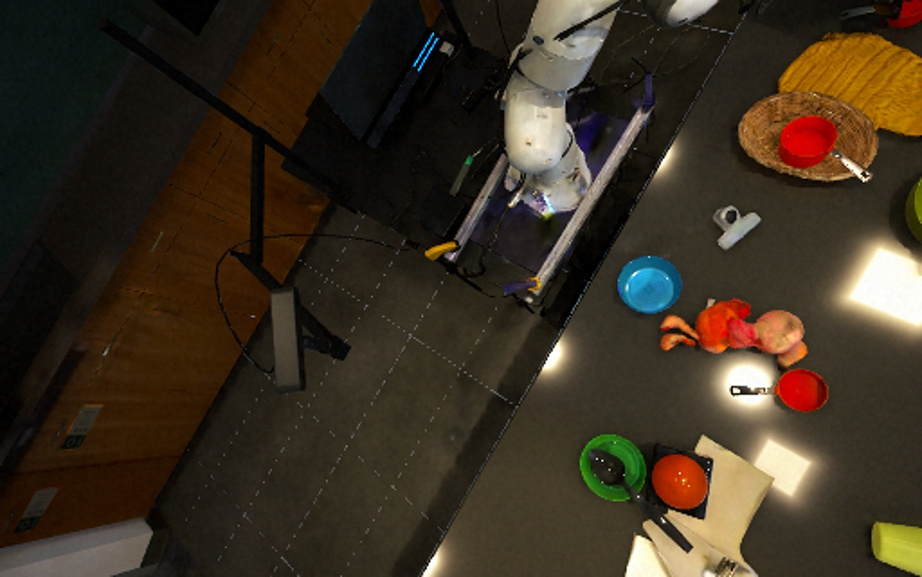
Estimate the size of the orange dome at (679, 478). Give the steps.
Physical size: about 10.6 cm
Edges: (671, 510), (688, 450)
Apparent size = sqrt((688 - 671)^2 + (510 - 450)^2) = 62 px
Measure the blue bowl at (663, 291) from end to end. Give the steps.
Physical size: about 11.9 cm
Edges: (649, 256), (649, 313)
Apparent size = 313 - 256 = 57 px
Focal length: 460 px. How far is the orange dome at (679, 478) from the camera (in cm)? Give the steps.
Depth = focal length * physical size / apparent size = 460 * 10.6 / 62 = 78.6 cm
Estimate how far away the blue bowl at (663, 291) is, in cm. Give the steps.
Depth = focal length * physical size / apparent size = 460 * 11.9 / 57 = 96.0 cm
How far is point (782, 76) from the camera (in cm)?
94.8
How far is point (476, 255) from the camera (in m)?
1.239
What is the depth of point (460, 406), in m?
2.027
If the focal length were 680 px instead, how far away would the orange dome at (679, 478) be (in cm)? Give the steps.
Depth = focal length * physical size / apparent size = 680 * 10.6 / 62 = 116.3 cm
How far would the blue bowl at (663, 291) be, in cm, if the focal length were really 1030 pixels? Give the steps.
Depth = focal length * physical size / apparent size = 1030 * 11.9 / 57 = 215.0 cm
